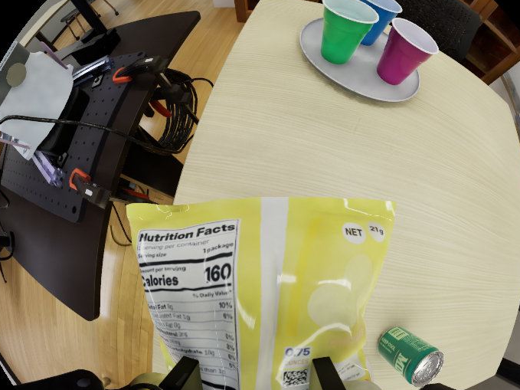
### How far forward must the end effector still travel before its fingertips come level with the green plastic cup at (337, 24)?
around 9.5 cm

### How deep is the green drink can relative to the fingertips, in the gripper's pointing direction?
around 12.1 cm

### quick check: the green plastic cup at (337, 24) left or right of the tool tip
right

